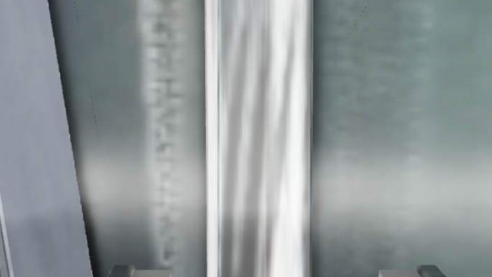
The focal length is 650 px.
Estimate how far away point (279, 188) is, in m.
0.183
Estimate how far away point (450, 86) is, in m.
0.196
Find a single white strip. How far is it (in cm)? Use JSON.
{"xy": [264, 59], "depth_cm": 18.2}
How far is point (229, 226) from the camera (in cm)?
18.3
